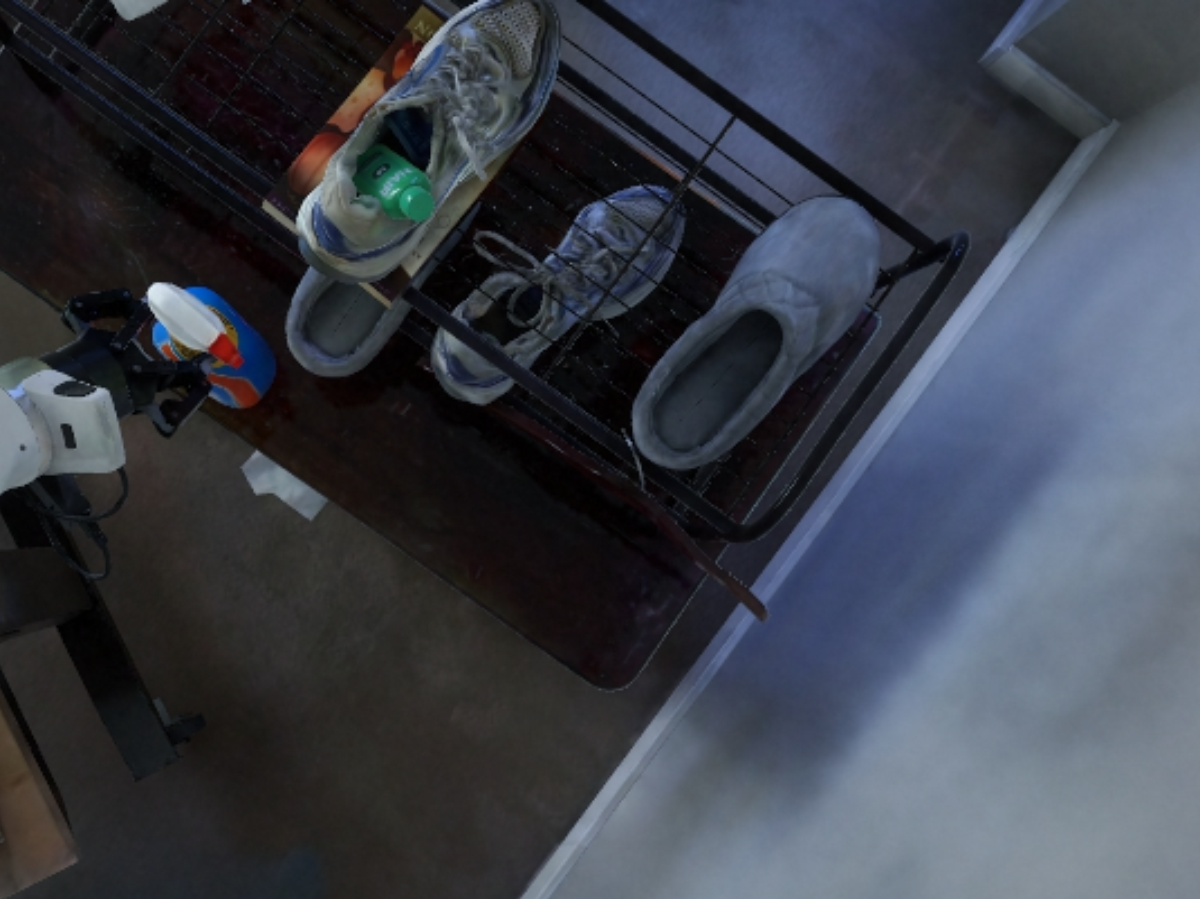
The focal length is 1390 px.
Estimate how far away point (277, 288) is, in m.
1.443
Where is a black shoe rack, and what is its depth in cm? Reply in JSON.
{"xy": [952, 245], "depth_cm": 109.1}
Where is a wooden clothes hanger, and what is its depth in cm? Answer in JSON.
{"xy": [588, 469], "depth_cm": 121.0}
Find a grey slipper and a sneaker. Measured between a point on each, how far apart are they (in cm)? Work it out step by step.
Grey slipper: pixel (840, 249), depth ≈ 108.4 cm
Sneaker: pixel (467, 115), depth ≈ 101.6 cm
Gap in the image plane ≈ 30.4 cm
Depth gap = 108.4 - 101.6 = 6.8 cm
Total distance = sqrt(gap in the image plane^2 + depth gap^2) = sqrt(30.4^2 + 6.8^2) = 31.2 cm
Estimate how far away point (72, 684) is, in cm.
220.7
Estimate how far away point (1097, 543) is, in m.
1.288
